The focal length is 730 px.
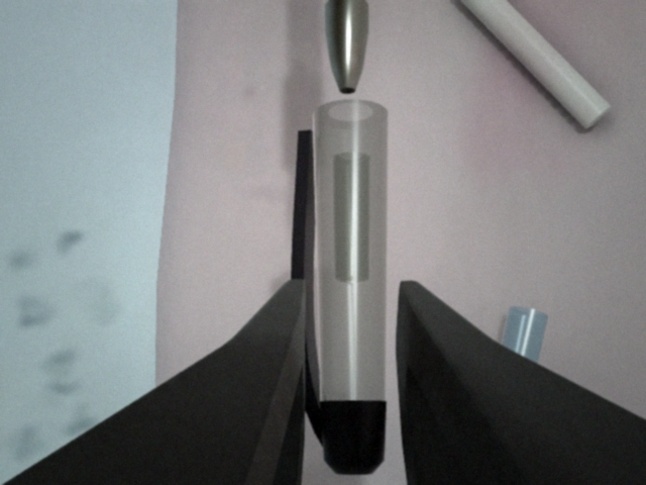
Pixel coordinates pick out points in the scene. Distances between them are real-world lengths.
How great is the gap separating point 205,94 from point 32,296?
2.84 inches

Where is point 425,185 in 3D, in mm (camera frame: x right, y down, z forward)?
(28, -16, 201)

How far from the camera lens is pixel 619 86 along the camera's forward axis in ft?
0.681

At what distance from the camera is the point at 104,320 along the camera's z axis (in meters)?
0.189

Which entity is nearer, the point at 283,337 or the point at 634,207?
the point at 283,337

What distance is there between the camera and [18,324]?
0.189 meters

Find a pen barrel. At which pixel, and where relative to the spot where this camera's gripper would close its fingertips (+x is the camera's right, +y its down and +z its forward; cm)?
(520, 31), offset (5.0, -7.0, 7.9)

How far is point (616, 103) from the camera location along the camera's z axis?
206mm

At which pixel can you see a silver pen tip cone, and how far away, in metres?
(340, 30), 0.124 metres

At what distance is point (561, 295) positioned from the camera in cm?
19.3

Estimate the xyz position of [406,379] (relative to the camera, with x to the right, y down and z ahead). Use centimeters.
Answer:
(1.3, 2.1, 11.1)

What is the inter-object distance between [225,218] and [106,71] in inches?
2.14

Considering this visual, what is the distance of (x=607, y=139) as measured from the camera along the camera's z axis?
204mm

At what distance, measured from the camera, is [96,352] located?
187 mm

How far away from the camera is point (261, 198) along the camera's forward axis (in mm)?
200

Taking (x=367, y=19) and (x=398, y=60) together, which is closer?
(x=367, y=19)

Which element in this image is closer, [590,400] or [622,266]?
[590,400]

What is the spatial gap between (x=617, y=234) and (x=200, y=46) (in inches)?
5.01

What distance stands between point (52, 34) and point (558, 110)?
0.476 ft
